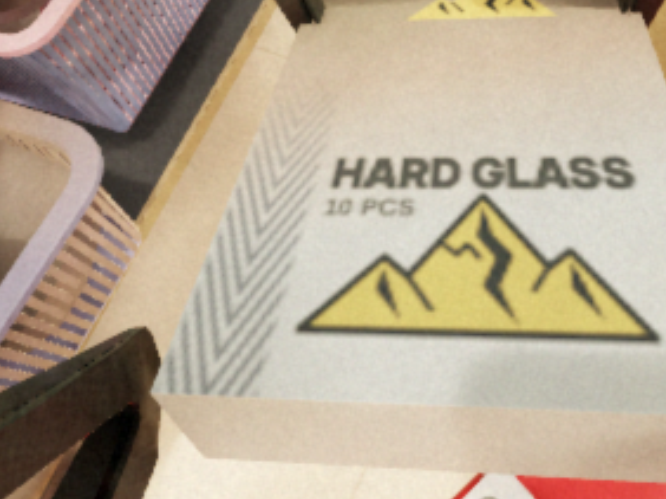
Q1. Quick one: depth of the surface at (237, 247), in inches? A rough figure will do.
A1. 5

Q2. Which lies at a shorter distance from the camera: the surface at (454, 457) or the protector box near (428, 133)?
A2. surface at (454, 457)

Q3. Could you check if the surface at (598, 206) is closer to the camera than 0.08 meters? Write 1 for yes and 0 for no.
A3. 0

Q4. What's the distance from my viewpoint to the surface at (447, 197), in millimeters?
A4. 114

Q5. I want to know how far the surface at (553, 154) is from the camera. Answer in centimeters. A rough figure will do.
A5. 12

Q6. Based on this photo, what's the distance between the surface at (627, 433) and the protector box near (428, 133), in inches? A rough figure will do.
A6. 3

